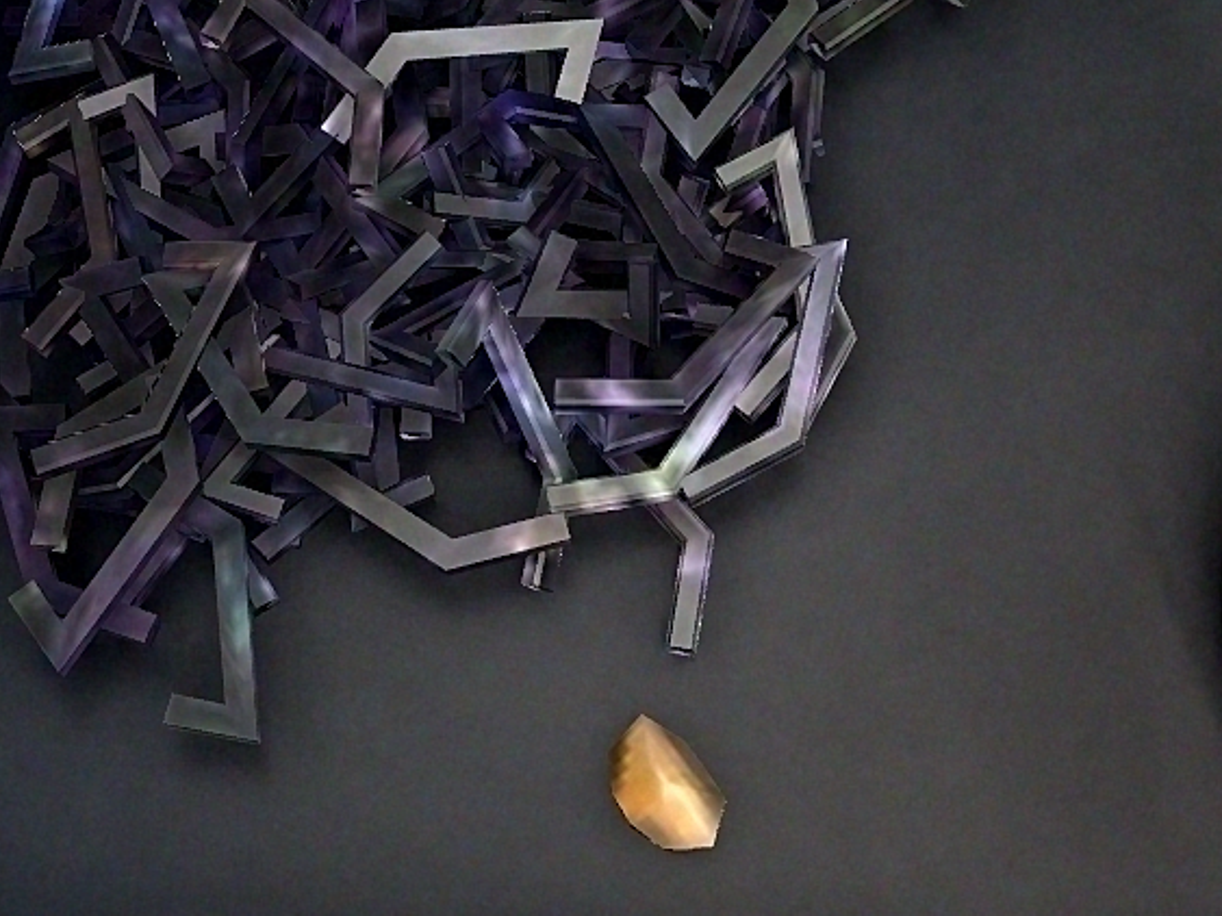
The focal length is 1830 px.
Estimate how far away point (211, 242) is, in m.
0.21
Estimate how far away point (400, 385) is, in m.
0.21
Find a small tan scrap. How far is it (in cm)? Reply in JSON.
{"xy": [647, 760], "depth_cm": 20.1}
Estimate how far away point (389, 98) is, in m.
0.23
